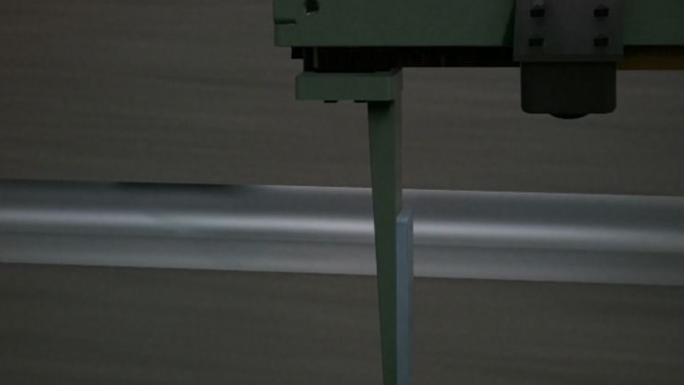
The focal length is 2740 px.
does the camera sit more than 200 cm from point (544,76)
No

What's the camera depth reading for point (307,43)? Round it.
I'd estimate 71 cm.

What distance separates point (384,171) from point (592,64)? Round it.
I'd say 7 cm.

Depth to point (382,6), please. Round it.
It's roughly 71 cm from the lens.

